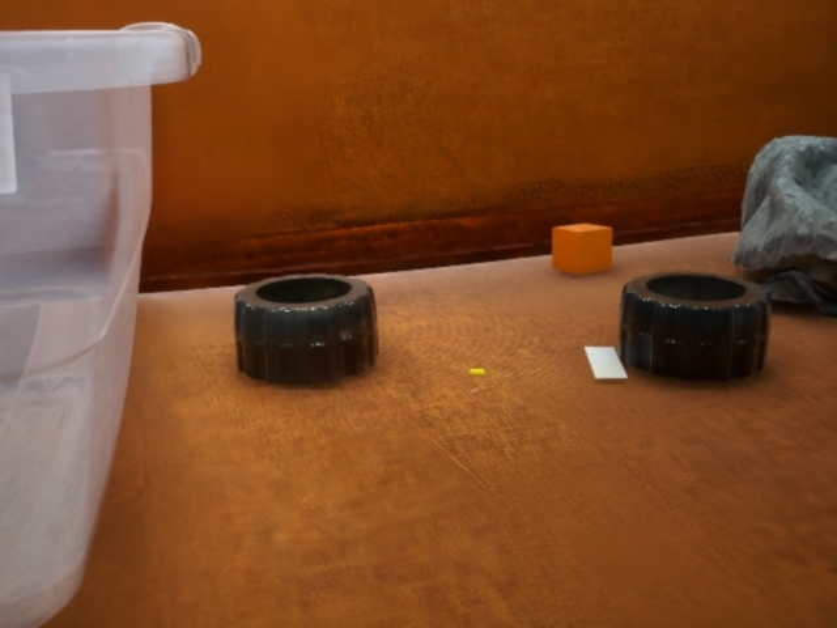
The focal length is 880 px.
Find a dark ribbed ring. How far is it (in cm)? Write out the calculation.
Pixel: (302, 312)
Opposite edges: (234, 333), (376, 325)
Size in pixels = √((376 - 234)² + (333 - 325)²) = 142 px
True size ≈ 5.9 cm
Distance = focal length × true size / size in pixels = 880 × 5.9 / 142 = 36.6 cm
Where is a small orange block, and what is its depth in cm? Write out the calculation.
Pixel: (593, 246)
Opposite edges: (551, 249), (611, 249)
Size in pixels = 611 - 551 = 60 px
True size ≈ 3.5 cm
Distance = focal length × true size / size in pixels = 880 × 3.5 / 60 = 51.3 cm
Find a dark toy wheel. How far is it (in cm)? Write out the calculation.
Pixel: (697, 312)
Opposite edges: (618, 321), (770, 331)
Size in pixels = √((770 - 618)² + (331 - 321)²) = 152 px
True size ≈ 5.9 cm
Distance = focal length × true size / size in pixels = 880 × 5.9 / 152 = 34.2 cm
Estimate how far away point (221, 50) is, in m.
0.515
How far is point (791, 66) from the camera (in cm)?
61.5
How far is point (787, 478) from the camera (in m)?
0.274
